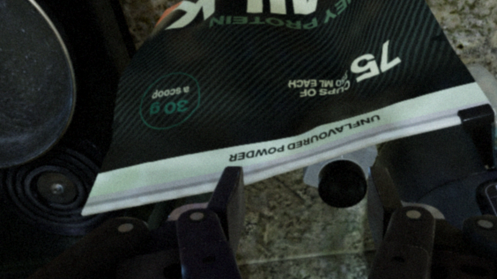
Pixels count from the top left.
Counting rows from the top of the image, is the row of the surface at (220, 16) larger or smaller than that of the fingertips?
smaller
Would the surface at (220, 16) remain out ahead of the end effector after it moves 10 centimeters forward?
yes
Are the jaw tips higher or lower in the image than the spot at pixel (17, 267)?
higher
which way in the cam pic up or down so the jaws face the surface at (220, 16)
up
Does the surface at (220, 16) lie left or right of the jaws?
left
